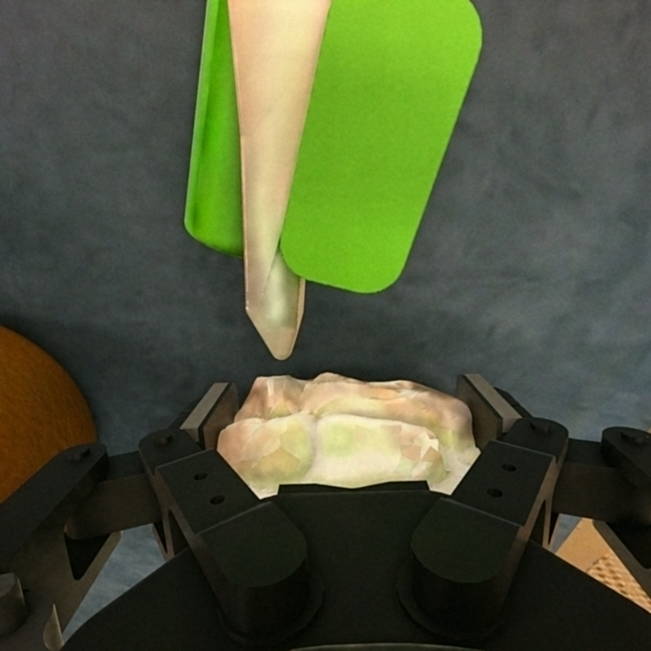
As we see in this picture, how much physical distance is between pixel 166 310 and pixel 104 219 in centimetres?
3.9

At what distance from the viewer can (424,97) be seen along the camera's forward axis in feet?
0.26

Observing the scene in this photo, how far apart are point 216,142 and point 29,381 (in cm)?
10.7

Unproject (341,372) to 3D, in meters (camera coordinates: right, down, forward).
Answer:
(0.007, 0.020, 0.178)

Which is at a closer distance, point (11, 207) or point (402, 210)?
point (402, 210)

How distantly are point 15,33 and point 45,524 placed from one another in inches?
5.52

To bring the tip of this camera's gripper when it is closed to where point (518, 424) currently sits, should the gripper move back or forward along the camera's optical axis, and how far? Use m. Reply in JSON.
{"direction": "back", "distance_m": 0.049}

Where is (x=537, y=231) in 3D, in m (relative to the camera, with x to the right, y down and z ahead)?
(0.076, -0.034, 0.150)

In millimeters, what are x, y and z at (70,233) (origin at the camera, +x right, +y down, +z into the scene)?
(-94, -34, 153)

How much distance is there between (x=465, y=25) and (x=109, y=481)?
0.396 ft

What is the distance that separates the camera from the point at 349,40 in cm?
7.6

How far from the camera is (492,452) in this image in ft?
0.27

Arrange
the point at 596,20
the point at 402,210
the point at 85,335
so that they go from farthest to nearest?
1. the point at 85,335
2. the point at 596,20
3. the point at 402,210

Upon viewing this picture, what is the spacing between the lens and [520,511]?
66mm

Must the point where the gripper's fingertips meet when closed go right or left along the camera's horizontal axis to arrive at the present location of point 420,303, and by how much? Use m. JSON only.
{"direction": "right", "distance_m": 0.030}

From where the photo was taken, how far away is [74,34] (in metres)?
0.12

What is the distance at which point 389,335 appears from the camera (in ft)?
0.56

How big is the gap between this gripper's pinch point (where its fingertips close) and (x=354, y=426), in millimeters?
40

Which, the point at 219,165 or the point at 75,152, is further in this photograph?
the point at 75,152

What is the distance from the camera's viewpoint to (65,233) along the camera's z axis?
0.502 ft

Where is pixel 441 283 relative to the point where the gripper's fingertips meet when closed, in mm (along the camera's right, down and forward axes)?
(37, -44, 6)

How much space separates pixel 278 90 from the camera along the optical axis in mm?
83

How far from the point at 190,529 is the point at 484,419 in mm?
86

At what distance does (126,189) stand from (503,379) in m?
0.17

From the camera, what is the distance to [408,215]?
90mm

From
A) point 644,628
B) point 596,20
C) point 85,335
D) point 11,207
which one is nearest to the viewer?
point 644,628

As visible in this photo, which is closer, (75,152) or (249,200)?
(249,200)
